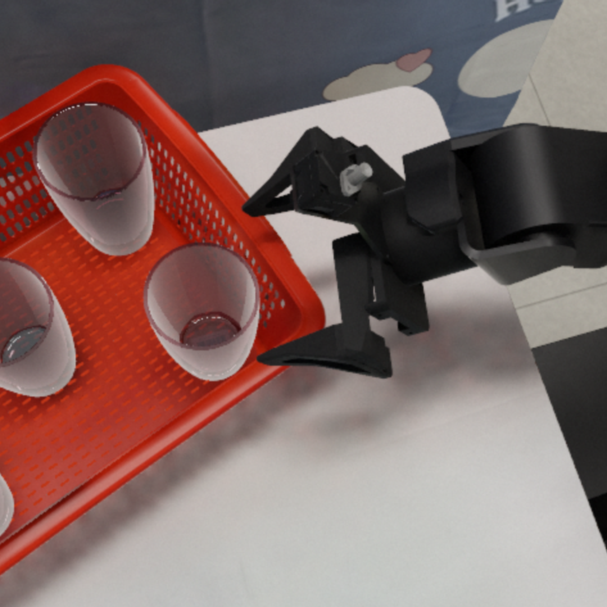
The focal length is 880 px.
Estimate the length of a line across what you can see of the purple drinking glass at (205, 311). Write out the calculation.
Physical size ≈ 7.4 cm
Edge pixels: (145, 311), (259, 311)
Size in the image = 259 − 145 = 114 px
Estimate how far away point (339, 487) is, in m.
0.686
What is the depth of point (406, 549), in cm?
67.8
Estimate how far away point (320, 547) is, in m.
0.672
